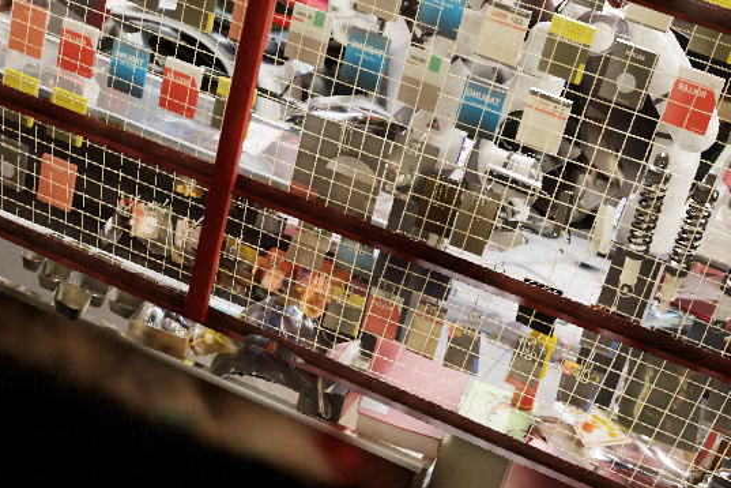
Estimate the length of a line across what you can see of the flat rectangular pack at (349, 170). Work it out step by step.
Physical size ~ 20.1 cm
Edge pixels: (298, 151), (381, 182)
Size in pixels = sqrt((381 - 298)**2 + (182 - 151)**2) = 89 px
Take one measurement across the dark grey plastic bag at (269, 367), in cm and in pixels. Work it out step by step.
Physical size ~ 25.4 cm
Edge pixels: (228, 352), (328, 389)
Size in pixels = sqrt((328 - 228)**2 + (389 - 352)**2) = 107 px
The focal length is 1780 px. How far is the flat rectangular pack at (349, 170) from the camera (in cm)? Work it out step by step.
Distance = focal length * physical size / size in pixels = 1780 * 20.1 / 89 = 402.0 cm
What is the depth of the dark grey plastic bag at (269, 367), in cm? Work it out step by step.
Distance = focal length * physical size / size in pixels = 1780 * 25.4 / 107 = 422.5 cm
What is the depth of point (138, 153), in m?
4.125
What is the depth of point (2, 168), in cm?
433.8
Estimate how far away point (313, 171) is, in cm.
395.8
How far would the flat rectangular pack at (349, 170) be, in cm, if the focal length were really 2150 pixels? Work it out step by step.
Distance = focal length * physical size / size in pixels = 2150 * 20.1 / 89 = 485.6 cm
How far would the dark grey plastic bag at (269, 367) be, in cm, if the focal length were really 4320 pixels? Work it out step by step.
Distance = focal length * physical size / size in pixels = 4320 * 25.4 / 107 = 1025.5 cm
